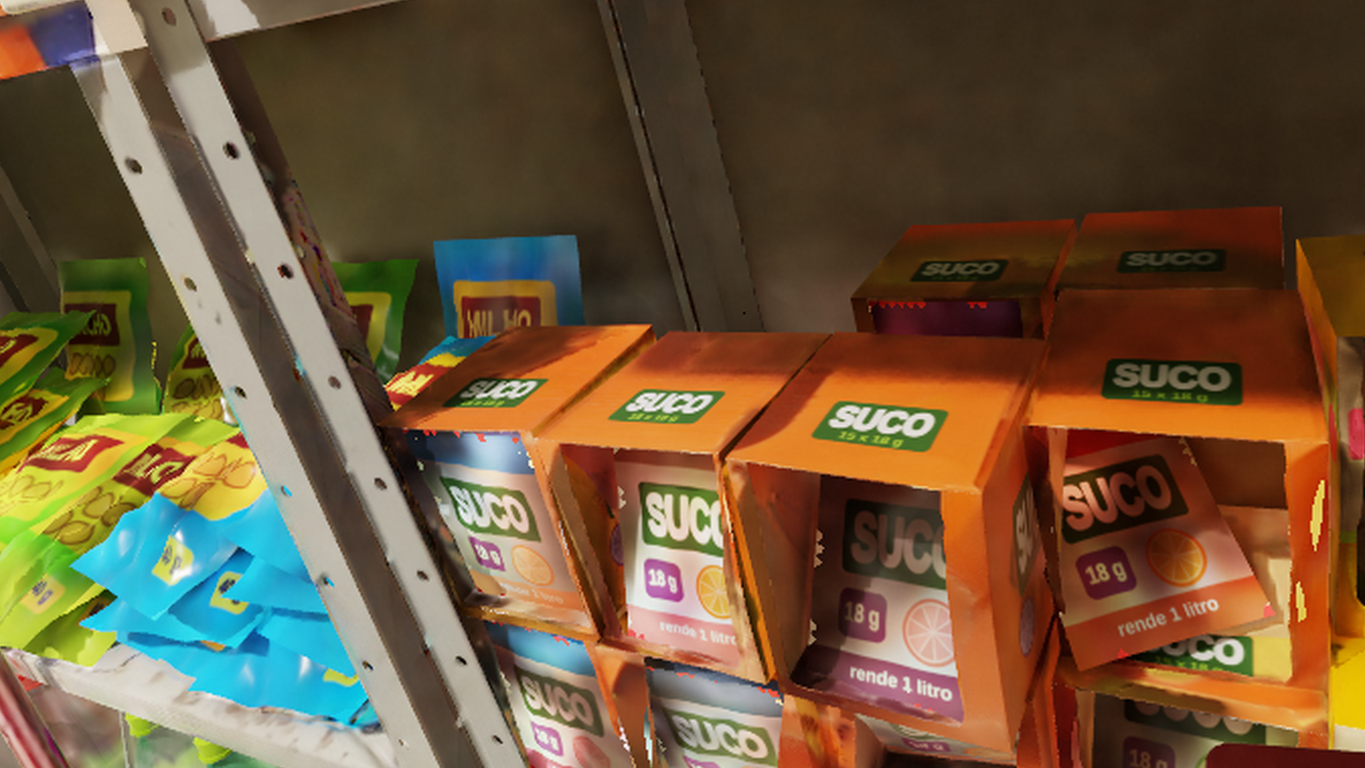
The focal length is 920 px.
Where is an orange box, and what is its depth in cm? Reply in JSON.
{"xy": [501, 471], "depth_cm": 38.0}
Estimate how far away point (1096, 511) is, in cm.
35.7
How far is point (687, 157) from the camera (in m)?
0.64
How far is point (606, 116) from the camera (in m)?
0.66
